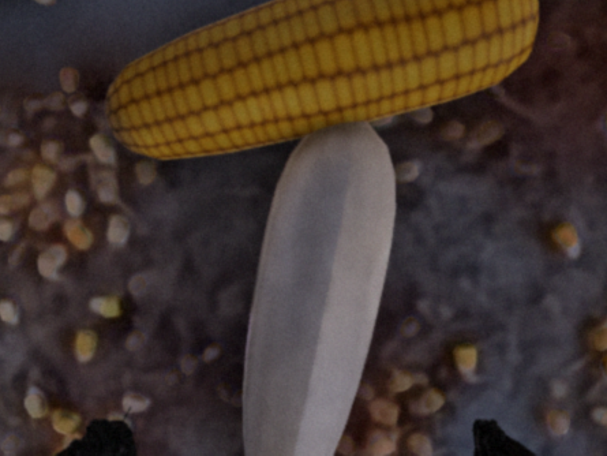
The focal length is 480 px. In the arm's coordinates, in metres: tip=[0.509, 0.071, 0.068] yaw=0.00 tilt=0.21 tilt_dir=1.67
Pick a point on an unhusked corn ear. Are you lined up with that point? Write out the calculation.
Unhusked corn ear: pixel (328, 337)
Where the gripper would land: (308, 338)
Offset right in the picture: about 0.006 m
Offset up in the picture: about 0.000 m
Picture right, in the arm's axes = (cos(yaw), sin(yaw)) = (cos(0.00), sin(0.00)) = (1.000, 0.000)
Picture up, in the arm's axes = (-sin(yaw), cos(yaw)) = (0.000, 1.000)
Move = offset right * picture right + offset up * picture up = 0.006 * (1.000, 0.000) + 0.000 * (0.000, 1.000) = (0.006, 0.000) m
Goal = tip + move = (0.509, 0.071) + (0.006, 0.000) = (0.515, 0.071) m
Length of the move = sqrt(0.006^2 + 0.000^2) = 0.006 m
Lined up (within 0.02 m)? 0.006 < 0.02, so yes
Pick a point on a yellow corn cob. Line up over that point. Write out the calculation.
Yellow corn cob: pixel (163, 109)
Where the gripper would land: (308, 338)
Offset right in the picture: about -0.045 m
Offset up in the picture: about 0.071 m
Picture right, in the arm's axes = (cos(yaw), sin(yaw)) = (cos(0.00), sin(0.00)) = (1.000, 0.000)
Picture up, in the arm's axes = (-sin(yaw), cos(yaw)) = (0.000, 1.000)
Move = offset right * picture right + offset up * picture up = -0.045 * (1.000, 0.000) + 0.071 * (0.000, 1.000) = (-0.045, 0.071) m
Goal = tip + move = (0.509, 0.071) + (-0.045, 0.071) = (0.464, 0.142) m
Length of the move = sqrt((-0.045)^2 + 0.071^2) = 0.084 m
Already lined up (within 0.02 m)? 0.084 >= 0.02, so no
